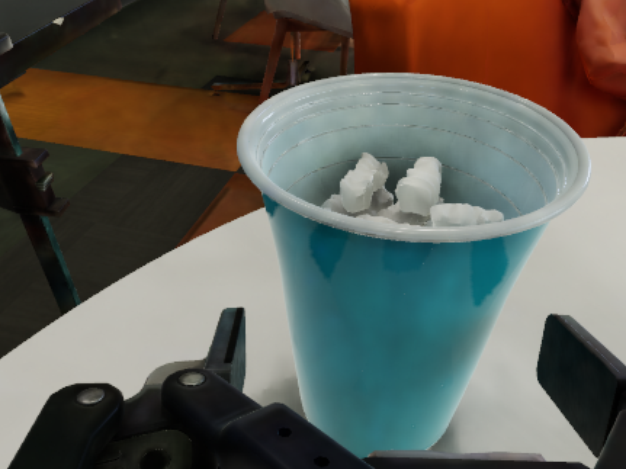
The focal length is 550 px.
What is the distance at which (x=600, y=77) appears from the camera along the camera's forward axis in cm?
84.5

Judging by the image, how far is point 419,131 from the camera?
0.20 m

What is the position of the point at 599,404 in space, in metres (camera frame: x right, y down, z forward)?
(0.067, 0.040, 0.129)

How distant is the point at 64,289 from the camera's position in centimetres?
37.8

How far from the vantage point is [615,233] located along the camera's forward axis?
318mm

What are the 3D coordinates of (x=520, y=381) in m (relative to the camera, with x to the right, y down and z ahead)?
(0.088, 0.062, 0.233)

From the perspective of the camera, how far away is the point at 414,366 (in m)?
0.16

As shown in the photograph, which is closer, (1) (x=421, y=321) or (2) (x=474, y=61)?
(1) (x=421, y=321)

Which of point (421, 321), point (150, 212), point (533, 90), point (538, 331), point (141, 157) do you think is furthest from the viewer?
point (141, 157)

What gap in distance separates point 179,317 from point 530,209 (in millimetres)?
167

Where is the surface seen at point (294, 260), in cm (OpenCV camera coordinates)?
(-0.5, 0.7, 15.2)

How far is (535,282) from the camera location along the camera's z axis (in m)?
0.28

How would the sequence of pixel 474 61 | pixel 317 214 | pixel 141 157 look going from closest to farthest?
pixel 317 214, pixel 474 61, pixel 141 157

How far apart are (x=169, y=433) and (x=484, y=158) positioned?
0.14 metres

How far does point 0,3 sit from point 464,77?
0.63 metres

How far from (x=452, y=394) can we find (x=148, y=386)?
0.340 ft

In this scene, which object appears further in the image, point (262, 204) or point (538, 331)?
point (262, 204)

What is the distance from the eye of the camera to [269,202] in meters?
0.15

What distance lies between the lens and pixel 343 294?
0.475 feet

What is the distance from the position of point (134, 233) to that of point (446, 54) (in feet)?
3.54

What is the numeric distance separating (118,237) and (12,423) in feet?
4.60

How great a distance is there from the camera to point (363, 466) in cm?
8.1

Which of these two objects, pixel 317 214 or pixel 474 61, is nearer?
pixel 317 214
